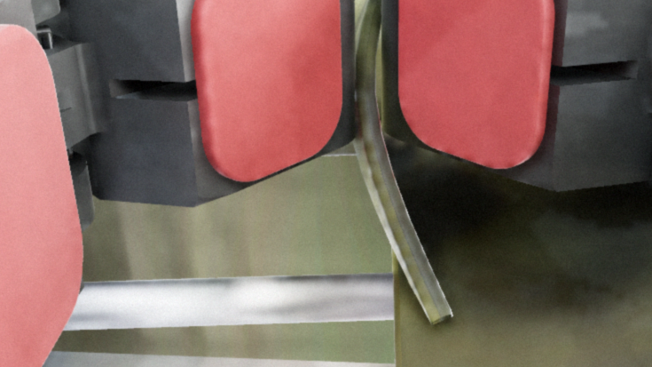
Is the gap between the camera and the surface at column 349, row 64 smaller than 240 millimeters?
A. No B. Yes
B. Yes
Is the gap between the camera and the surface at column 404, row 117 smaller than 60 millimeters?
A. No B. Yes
A. No
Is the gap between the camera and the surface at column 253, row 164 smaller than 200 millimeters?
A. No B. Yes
B. Yes
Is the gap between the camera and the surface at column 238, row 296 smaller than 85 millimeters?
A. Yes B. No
B. No
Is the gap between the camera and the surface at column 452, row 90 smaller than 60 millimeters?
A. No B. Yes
A. No
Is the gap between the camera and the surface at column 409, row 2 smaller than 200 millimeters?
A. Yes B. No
A. Yes
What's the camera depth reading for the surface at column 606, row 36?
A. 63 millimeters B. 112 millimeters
B. 112 millimeters
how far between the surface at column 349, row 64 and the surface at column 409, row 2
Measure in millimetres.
16 millimeters
